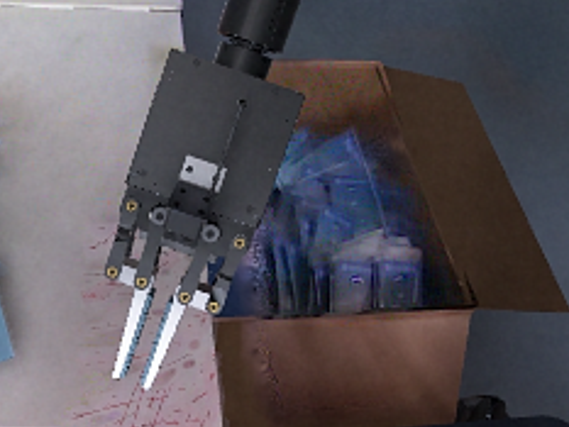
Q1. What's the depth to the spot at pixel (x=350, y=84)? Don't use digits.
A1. One hundred thirty-nine centimetres.

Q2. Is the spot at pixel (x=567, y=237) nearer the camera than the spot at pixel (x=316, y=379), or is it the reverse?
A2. The spot at pixel (x=316, y=379).

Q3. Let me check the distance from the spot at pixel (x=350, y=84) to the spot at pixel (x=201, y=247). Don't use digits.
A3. Ninety-four centimetres.

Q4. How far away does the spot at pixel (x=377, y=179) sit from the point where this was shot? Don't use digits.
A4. One hundred forty-one centimetres.

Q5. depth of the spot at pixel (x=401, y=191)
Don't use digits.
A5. One hundred thirty-two centimetres.

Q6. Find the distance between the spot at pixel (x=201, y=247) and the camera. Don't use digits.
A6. Fifty centimetres.

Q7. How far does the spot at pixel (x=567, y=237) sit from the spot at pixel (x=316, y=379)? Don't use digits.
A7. Eighty-four centimetres.

